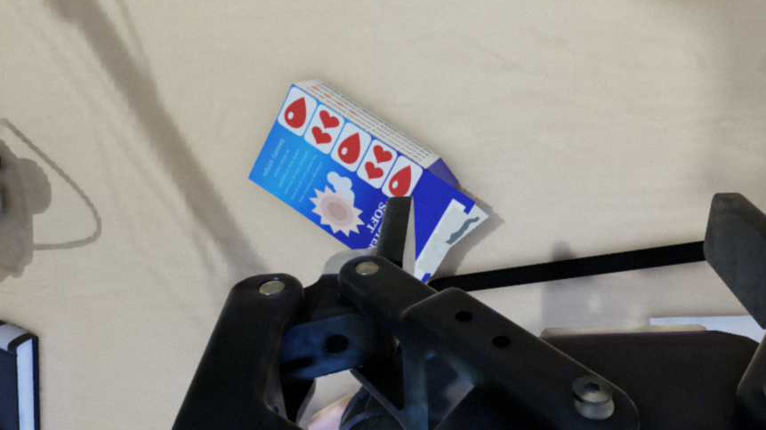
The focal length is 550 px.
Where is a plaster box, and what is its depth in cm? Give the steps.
Location: (350, 171)
Opposite edges: (334, 237), (401, 132)
Span in pixels = sqrt((401 - 334)**2 + (237 - 132)**2) = 125 px
Physical span ~ 8.0 cm
Distance = focal length * physical span / span in pixels = 550 * 8.0 / 125 = 35.2 cm
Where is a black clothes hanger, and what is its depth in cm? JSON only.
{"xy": [487, 277], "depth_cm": 36.6}
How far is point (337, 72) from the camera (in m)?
0.358
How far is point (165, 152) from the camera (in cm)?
41.1
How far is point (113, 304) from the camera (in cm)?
47.1
